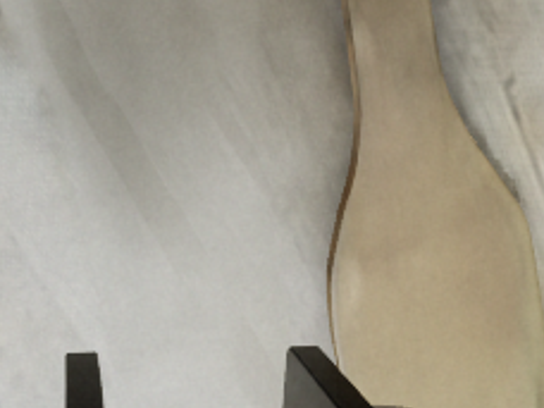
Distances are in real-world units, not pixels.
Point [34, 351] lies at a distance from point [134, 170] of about 59 mm.
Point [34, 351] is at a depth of 200 mm.
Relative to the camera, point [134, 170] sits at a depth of 198 mm.
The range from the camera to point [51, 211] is 194 mm.
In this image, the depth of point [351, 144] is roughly 214 mm.
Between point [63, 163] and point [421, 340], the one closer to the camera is point [63, 163].
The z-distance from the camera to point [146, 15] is 192 mm.
